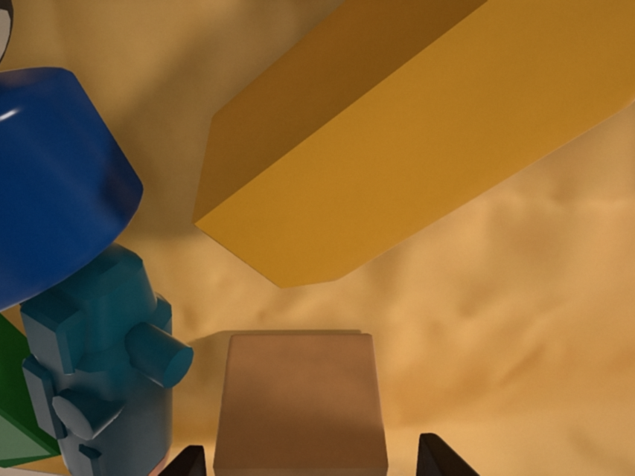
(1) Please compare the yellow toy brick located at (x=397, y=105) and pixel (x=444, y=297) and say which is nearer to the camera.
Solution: The yellow toy brick located at (x=397, y=105)
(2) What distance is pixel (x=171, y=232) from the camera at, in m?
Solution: Approximately 0.103 m
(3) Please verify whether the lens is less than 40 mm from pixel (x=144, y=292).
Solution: No
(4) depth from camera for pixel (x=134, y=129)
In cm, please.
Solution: Approximately 9.0 cm
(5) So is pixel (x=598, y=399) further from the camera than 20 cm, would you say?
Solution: No
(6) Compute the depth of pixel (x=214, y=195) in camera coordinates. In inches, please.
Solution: Approximately 2.6 in
